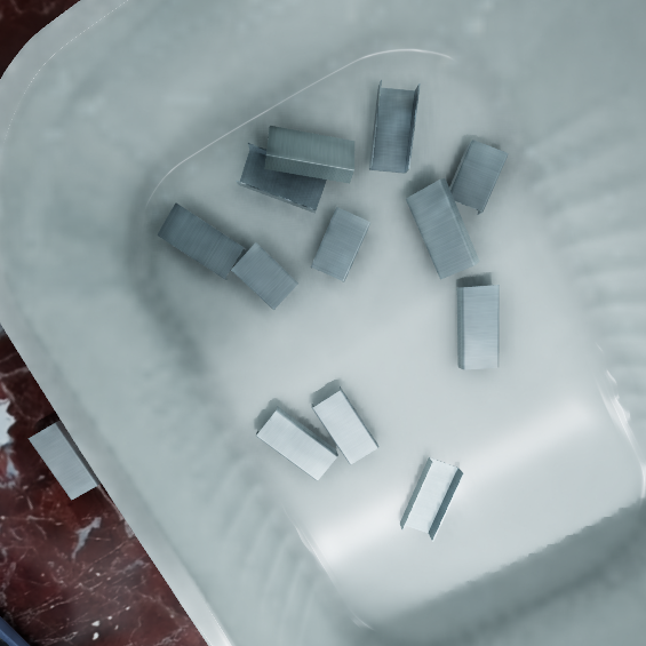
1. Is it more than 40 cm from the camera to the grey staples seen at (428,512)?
nope
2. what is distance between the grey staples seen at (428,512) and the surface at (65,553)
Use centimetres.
14.9 cm
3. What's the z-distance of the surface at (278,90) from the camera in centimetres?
15.9 cm
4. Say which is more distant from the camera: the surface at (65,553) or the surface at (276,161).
the surface at (65,553)
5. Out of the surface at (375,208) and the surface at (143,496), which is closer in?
the surface at (143,496)
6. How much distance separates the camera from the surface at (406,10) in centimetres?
15.0 cm
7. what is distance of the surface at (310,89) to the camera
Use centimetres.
16.2 cm
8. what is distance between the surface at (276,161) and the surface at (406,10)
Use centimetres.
5.9 cm
